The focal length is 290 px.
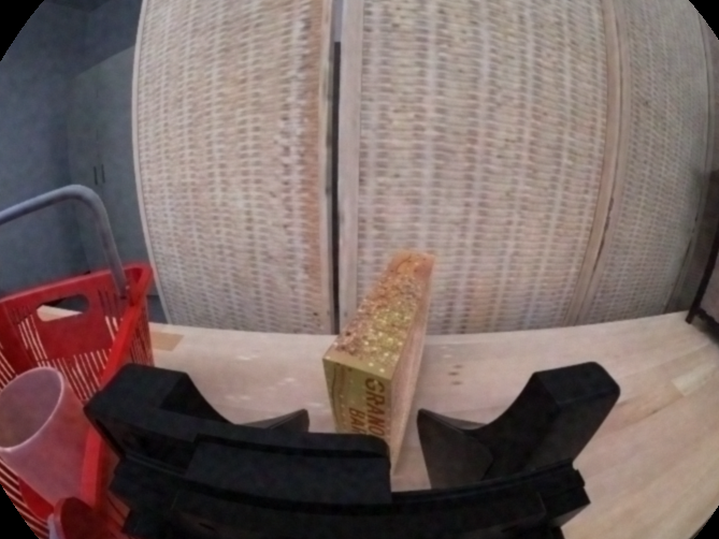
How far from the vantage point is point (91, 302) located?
0.167 metres

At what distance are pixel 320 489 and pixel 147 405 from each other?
1.37 inches

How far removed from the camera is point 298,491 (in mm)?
29

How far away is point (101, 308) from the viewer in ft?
0.566

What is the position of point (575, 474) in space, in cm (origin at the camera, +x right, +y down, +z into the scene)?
(3.5, 3.4, 3.0)

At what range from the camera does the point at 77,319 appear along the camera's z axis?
0.161m

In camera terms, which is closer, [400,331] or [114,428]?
[114,428]

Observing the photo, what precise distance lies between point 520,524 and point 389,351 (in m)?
0.115

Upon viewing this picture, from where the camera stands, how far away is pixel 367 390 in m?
0.129

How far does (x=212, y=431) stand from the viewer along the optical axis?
0.036m

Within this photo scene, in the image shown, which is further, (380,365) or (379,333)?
(379,333)

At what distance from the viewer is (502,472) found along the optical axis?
5.3 centimetres

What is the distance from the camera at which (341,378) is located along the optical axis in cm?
13.4

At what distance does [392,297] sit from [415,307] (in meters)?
0.017

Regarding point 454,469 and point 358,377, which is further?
point 358,377

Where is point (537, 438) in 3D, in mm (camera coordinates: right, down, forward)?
(35, 34, 43)

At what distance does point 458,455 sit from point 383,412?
0.182ft
